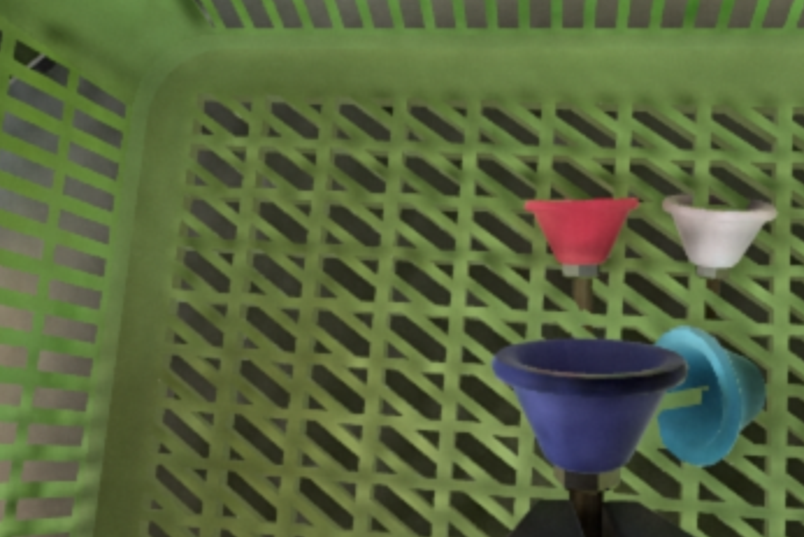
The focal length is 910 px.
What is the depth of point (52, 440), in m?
0.21
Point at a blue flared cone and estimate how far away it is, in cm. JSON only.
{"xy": [605, 419], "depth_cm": 9.4}
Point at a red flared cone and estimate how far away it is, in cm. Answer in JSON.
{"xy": [582, 235], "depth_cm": 17.9}
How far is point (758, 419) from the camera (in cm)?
17.7
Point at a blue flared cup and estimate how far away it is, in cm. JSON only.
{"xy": [730, 403], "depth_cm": 16.0}
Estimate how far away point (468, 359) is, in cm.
20.0
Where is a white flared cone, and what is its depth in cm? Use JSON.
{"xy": [716, 252], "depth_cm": 17.7}
